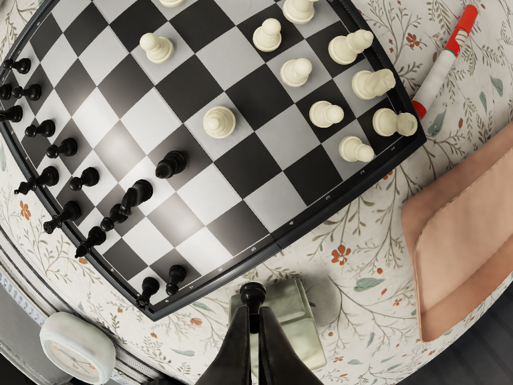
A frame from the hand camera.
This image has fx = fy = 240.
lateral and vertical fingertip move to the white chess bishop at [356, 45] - Right by 0.050 m; up by 0.112 m
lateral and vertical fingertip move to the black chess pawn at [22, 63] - Left by 0.158 m; up by 0.129 m
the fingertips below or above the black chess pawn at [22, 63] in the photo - Below
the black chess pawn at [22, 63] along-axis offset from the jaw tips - 0.061 m
